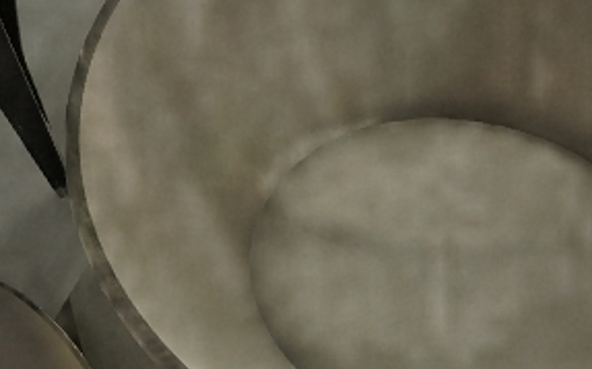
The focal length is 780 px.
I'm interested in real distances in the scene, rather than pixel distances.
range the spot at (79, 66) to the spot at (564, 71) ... 10 centimeters.
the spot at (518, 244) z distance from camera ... 14 centimeters.
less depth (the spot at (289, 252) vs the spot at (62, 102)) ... The spot at (289, 252).
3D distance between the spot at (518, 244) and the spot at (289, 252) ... 4 centimeters.
